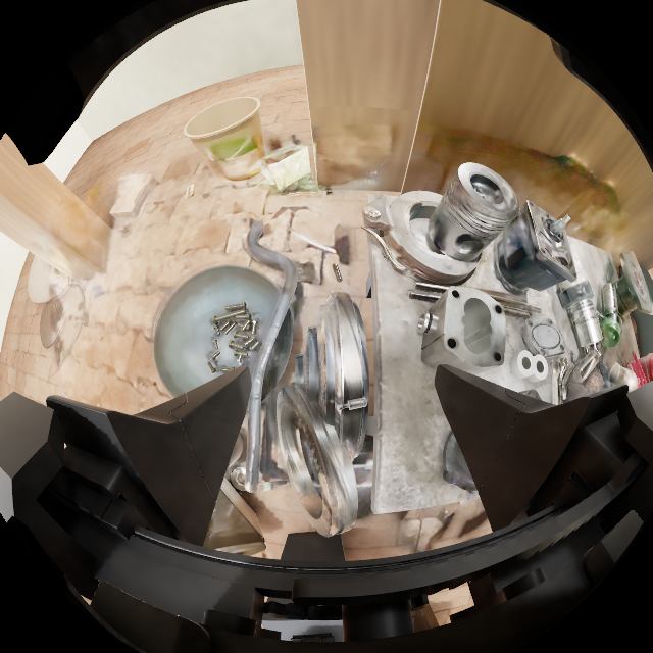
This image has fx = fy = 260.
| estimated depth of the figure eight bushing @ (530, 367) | 30.8 centimetres |
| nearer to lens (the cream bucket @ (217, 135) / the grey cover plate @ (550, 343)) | The grey cover plate |
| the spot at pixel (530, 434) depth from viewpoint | 5.1 centimetres |
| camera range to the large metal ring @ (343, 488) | 30.3 centimetres |
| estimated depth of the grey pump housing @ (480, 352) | 28.7 centimetres |
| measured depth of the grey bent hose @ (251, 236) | 64.1 centimetres |
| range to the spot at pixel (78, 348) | 74.0 centimetres |
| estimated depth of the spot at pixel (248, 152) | 74.5 centimetres |
